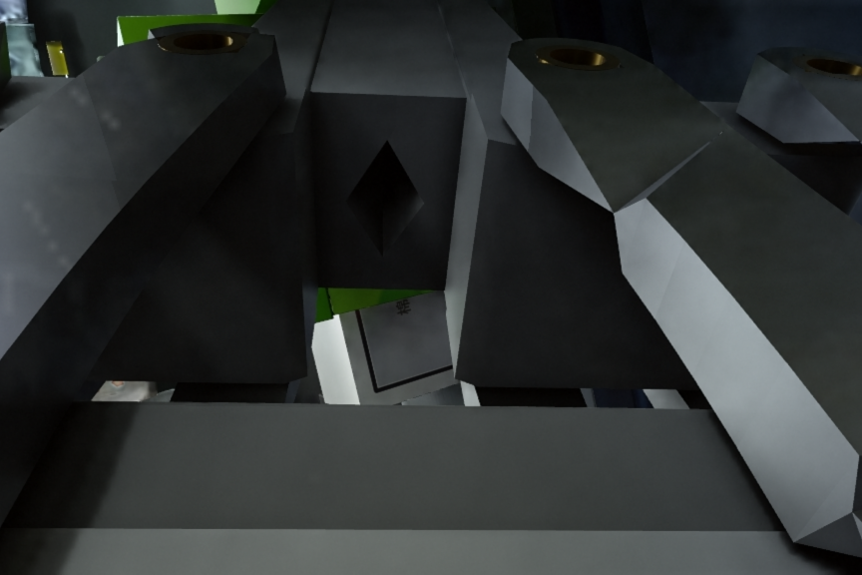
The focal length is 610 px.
sensor-to-point at (695, 43) distance: 33.3 centimeters.
sensor-to-point at (403, 359) distance: 53.6 centimeters.
sensor-to-point at (621, 405) distance: 39.6 centimeters.
lateral move to align with the point at (403, 359): Right: 1.3 centimeters.
required lateral move for the point at (695, 43): Right.
